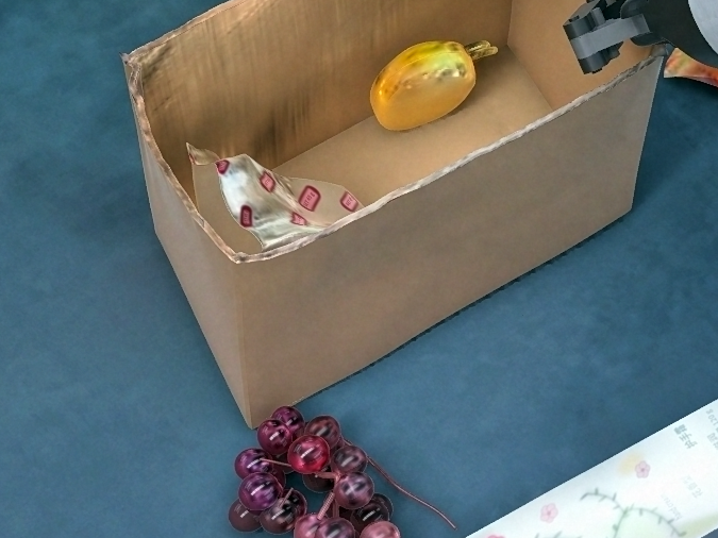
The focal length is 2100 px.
depth of the dark red grapes located at (x=264, y=492)
(in m)
Answer: 1.024
depth of the spot at pixel (x=599, y=305)
(in m)
Answer: 1.123
depth of the spot at pixel (x=243, y=117)
(in m)
Answer: 1.098
depth of the spot at pixel (x=413, y=50)
(in m)
Answer: 1.123
depth of the spot at pixel (x=389, y=440)
(in m)
Answer: 1.086
